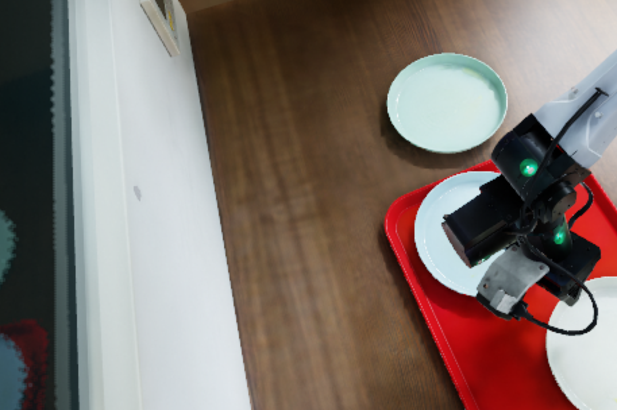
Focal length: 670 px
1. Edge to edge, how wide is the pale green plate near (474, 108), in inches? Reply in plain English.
Edge to edge, the pale green plate near (474, 108) spans about 7.3 inches.
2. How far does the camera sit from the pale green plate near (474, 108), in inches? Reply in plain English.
The z-distance from the camera to the pale green plate near (474, 108) is 40.9 inches.
